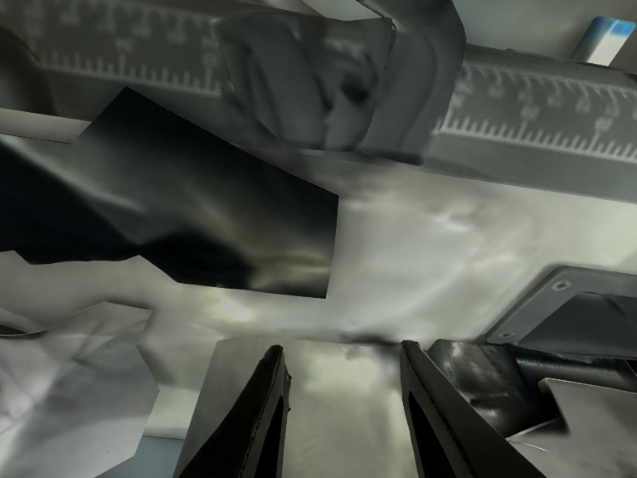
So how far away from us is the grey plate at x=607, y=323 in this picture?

The depth is 0.188 m.

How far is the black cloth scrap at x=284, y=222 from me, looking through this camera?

I'd estimate 0.111 m.

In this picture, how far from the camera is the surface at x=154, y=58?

The surface at x=154, y=58 sits about 0.088 m away.

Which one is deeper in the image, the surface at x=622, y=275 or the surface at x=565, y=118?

The surface at x=622, y=275, I'd say.

